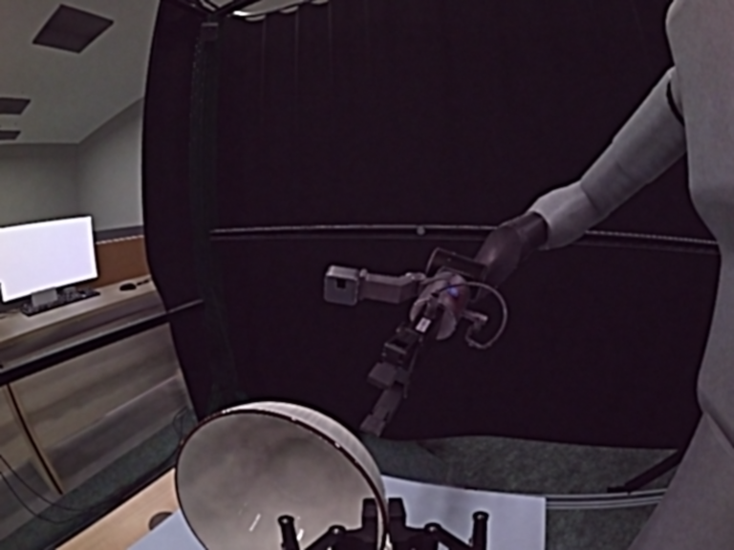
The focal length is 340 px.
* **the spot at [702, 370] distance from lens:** 173 mm
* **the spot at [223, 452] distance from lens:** 170 mm
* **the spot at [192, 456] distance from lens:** 146 mm
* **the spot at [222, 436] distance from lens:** 166 mm
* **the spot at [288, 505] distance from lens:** 175 mm
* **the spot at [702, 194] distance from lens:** 165 mm
